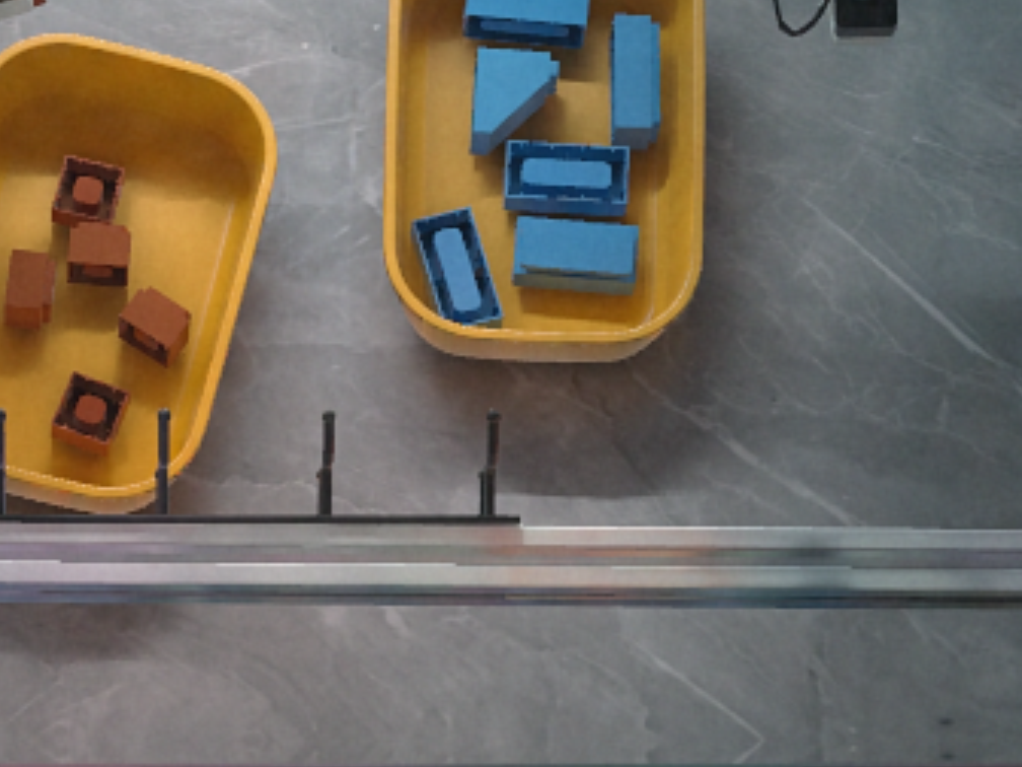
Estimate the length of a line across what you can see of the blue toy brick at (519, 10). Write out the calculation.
Actual size ≈ 6.4 cm
Edge pixels: (466, 6), (586, 17)
Size in pixels = √((586 − 466)² + (17 − 6)²) = 121 px
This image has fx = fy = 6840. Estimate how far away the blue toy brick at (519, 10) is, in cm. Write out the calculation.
Depth = focal length × actual size / size in pixels = 6840 × 6.4 / 121 = 361.8 cm
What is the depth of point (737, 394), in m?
3.57
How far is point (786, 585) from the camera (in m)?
3.11
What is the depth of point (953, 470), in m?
3.56
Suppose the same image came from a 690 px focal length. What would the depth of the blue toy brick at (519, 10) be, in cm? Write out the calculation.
Depth = focal length × actual size / size in pixels = 690 × 6.4 / 121 = 36.5 cm
